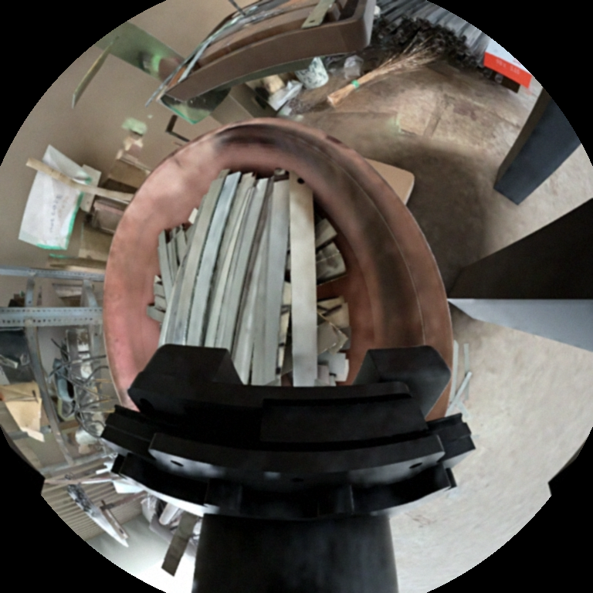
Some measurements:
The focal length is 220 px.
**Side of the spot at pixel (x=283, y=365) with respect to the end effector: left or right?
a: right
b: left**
b

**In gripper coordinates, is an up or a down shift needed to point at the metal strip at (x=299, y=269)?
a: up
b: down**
a

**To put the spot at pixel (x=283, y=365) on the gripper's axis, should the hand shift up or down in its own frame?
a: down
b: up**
a

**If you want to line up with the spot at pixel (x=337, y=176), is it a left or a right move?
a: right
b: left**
a

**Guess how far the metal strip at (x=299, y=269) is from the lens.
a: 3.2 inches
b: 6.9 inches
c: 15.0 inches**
b

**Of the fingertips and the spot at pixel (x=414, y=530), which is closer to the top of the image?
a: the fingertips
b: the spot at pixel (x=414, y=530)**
a

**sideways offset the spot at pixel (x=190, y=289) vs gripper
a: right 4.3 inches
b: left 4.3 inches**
b

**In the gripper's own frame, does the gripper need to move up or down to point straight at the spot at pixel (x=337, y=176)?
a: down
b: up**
b

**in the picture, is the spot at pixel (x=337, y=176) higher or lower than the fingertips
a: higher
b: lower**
a

